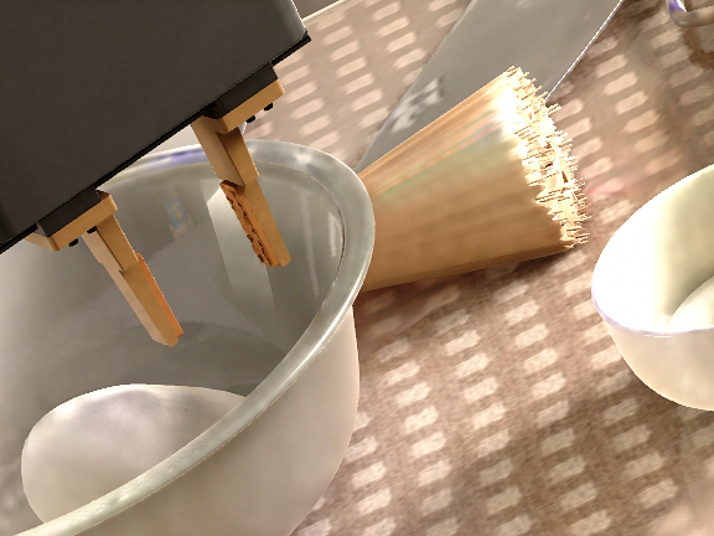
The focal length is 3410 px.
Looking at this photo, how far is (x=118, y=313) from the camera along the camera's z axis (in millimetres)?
1362

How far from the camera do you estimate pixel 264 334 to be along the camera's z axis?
1.34 m

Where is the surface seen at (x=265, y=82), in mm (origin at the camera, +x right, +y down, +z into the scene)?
(-32, -65, 1191)

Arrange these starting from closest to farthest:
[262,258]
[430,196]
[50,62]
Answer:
[50,62]
[262,258]
[430,196]

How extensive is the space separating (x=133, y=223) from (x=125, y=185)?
0.62 inches

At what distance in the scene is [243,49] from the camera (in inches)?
46.46

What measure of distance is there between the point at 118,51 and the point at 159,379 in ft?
0.77

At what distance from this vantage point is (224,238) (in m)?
1.34

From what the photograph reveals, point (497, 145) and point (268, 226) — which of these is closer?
point (268, 226)

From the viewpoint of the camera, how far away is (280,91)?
1.19m

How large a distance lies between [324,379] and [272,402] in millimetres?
52

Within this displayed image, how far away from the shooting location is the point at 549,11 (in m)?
1.47

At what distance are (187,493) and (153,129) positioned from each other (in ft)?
0.41

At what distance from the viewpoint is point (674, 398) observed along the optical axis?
3.805 feet

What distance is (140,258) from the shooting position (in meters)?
1.19

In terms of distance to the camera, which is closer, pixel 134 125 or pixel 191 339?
pixel 134 125

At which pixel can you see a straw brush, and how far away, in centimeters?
(471, 180), 130.4 centimeters

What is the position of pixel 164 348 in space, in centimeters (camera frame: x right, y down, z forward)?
(-7.7, 3.2, 136.1)
